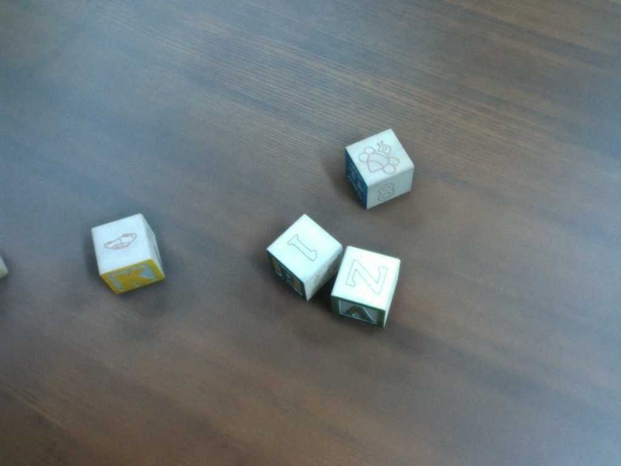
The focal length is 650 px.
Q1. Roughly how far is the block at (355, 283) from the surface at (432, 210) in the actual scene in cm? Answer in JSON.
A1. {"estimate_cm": 8.1}

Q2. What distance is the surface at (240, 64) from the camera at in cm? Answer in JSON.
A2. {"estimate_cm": 45.2}

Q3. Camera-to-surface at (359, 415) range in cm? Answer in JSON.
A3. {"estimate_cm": 34.3}

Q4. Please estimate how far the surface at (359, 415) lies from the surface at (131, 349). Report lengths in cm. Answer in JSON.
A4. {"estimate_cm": 13.2}

